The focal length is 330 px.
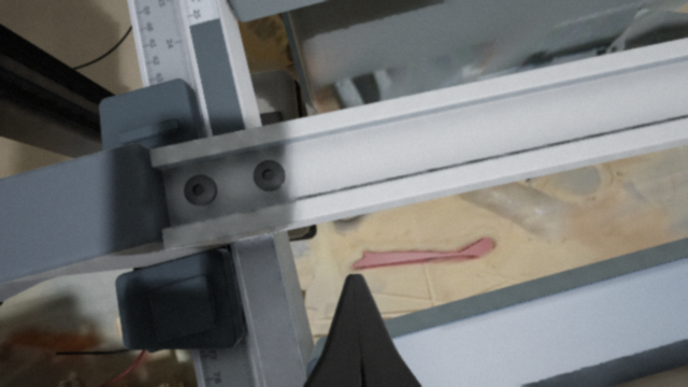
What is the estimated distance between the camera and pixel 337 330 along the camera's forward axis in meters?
0.073

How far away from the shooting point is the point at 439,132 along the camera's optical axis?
9.7 centimetres

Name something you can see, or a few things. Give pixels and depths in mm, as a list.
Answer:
- red push stick [481,248]: 991 mm

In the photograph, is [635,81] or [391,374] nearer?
[391,374]

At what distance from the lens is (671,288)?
0.452ft

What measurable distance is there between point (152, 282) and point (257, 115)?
0.102m

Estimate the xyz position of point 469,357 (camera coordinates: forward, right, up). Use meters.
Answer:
(0.136, 0.052, -0.068)

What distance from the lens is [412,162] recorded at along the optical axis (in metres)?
0.096

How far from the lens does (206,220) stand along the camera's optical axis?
0.089m

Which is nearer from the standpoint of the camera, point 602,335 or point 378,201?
point 378,201

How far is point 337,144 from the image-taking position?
3.80 inches

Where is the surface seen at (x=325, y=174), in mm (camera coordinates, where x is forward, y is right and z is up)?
(95, -5, 5)

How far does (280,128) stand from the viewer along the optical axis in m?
0.092

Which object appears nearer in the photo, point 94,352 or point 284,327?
point 284,327

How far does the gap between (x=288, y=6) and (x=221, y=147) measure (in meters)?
0.141

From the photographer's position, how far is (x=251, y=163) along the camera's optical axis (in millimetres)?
96

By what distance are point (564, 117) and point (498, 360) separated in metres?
0.099

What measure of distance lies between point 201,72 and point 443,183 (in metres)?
0.136
